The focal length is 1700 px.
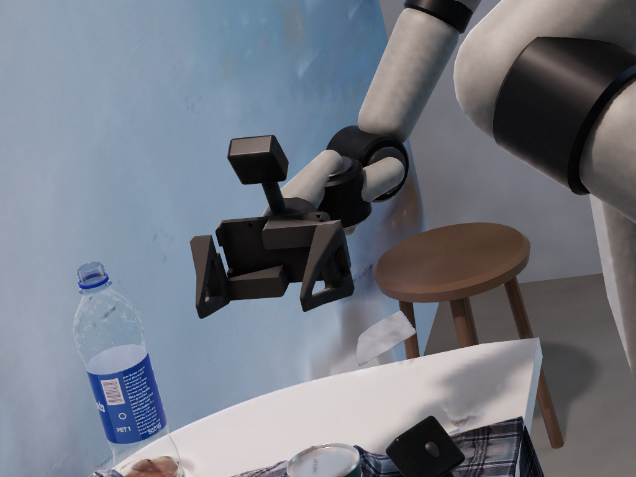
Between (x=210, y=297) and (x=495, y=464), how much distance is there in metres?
0.320

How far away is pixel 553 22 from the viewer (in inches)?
39.00

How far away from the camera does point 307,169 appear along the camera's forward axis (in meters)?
1.538

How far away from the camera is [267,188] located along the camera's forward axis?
147.8 centimetres

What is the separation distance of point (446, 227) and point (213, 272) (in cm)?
163.5

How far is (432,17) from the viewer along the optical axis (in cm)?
158.8

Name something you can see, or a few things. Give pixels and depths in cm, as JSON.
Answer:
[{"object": "clear plastic bottle", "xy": [100, 348], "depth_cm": 160.2}]

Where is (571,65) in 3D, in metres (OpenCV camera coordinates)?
(0.145, -0.099, 0.975)

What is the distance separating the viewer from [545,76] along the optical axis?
0.978 meters

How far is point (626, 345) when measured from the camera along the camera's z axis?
122.5cm

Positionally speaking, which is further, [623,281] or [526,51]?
[623,281]

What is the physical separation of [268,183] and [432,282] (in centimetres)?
140.8

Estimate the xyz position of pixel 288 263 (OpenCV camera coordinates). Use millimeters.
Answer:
(-26, 22, 1496)

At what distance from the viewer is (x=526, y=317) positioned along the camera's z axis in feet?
9.820

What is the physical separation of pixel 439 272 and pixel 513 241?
153 millimetres

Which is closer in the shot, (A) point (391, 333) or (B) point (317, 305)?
(B) point (317, 305)

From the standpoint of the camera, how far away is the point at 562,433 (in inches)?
123.12

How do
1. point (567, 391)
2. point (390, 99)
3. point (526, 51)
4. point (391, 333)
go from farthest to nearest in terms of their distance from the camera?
point (567, 391) → point (391, 333) → point (390, 99) → point (526, 51)
